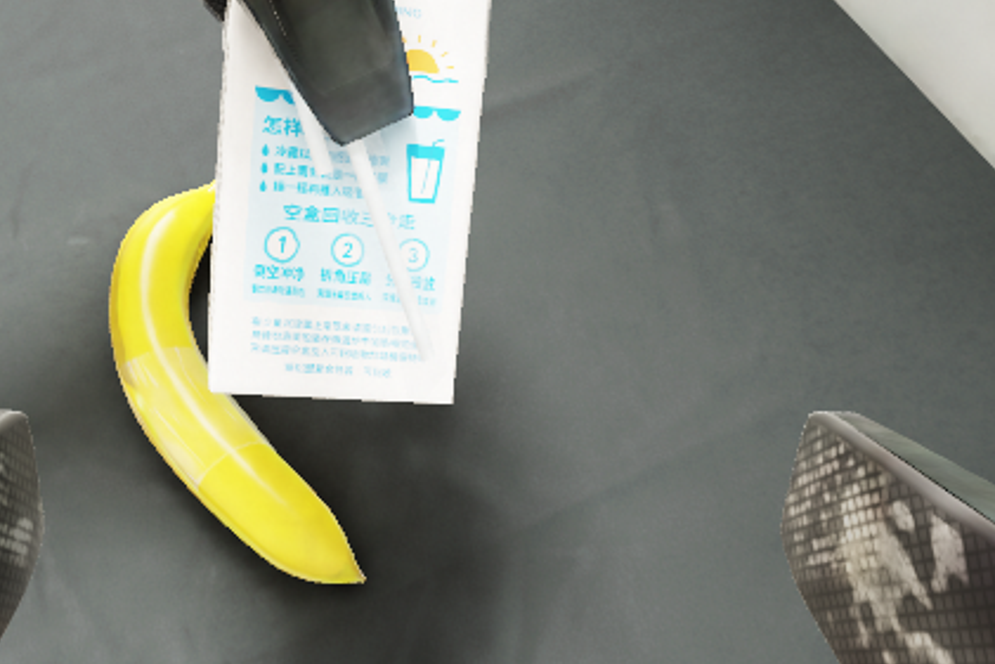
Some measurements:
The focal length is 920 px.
Where does the yellow banana seen at <235, 471> lie vertically with respect to the gripper's line of approach, according to the wrist camera? down 11.9 centimetres
How far across, left or right, is the yellow banana seen at <235, 471> from the jaws? left 5.7 centimetres
How far from the tips of my gripper is the surface at <69, 100>? 39.7 centimetres
can u tell if the white rectangular packet seen at <317, 258> is left or right of gripper left
If the end effector travels 25 centimetres straight along where it's pointed, does it stop short of the white rectangular packet seen at <317, 258>? Reply YES or NO. NO
